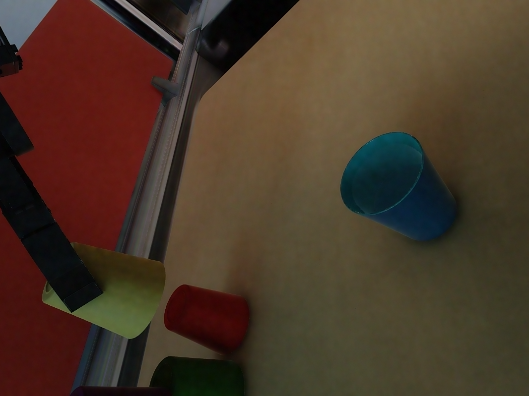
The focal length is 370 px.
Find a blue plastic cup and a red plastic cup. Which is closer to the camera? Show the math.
Blue plastic cup: pixel (405, 174), depth ~ 33.7 cm
Red plastic cup: pixel (200, 311), depth ~ 43.2 cm
Comparison: 33.7 < 43.2
Closer to the camera: blue plastic cup
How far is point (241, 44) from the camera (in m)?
1.246
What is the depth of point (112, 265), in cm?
32.8
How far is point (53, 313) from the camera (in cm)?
60.2
